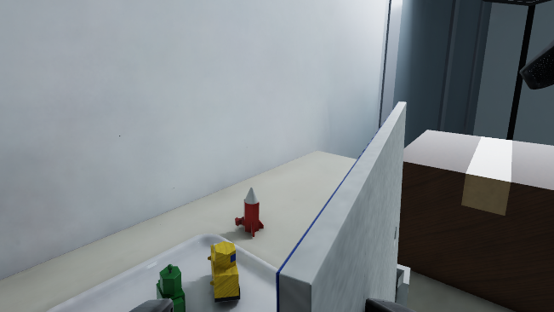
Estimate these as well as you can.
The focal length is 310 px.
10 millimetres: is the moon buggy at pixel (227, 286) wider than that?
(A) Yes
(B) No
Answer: A
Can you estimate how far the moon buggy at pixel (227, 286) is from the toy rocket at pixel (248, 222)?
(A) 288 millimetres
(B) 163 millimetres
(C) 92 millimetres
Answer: B
